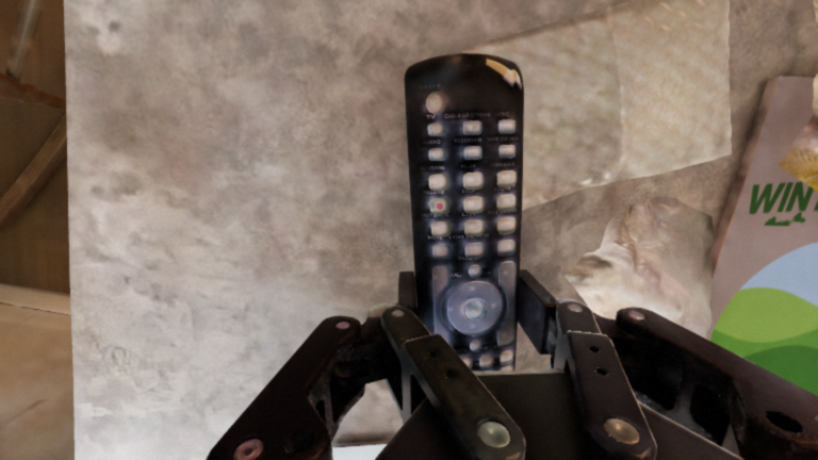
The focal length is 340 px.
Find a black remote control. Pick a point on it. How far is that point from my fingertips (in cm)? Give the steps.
Where the fingertips would meet: pixel (462, 287), depth ≈ 16.8 cm
Black remote control: pixel (474, 285), depth ≈ 14.7 cm
Ahead = object depth − fingertip depth = 14.7 − 16.8 = -2.1 cm
Right of the fingertips ≈ 0.2 cm
Down from the fingertips ≈ -0.4 cm
Distance = √(ahead² + right² + down²) = √((-2.1)² + 0.2² + (-0.4)²) = 2.1 cm
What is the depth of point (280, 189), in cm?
17.9
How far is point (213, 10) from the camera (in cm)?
15.4
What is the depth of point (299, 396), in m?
0.083
